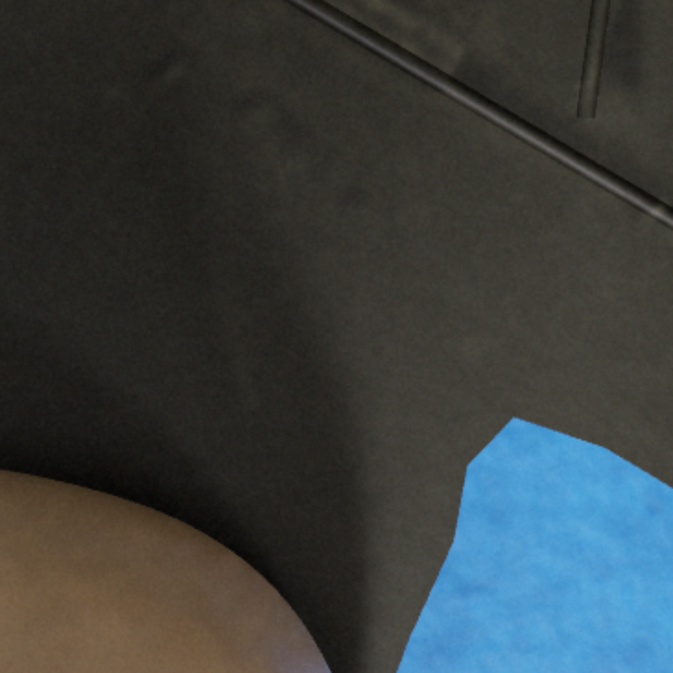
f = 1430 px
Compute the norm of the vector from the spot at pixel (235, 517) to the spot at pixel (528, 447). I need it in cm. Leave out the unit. 3.5
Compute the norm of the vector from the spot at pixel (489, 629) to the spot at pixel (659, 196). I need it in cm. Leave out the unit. 5.5
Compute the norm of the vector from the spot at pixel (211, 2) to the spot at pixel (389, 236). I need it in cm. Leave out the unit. 3.4
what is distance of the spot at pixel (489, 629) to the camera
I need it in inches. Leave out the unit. 6.8
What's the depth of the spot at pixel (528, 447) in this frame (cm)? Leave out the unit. 17.1
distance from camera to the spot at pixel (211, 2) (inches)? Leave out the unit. 6.2
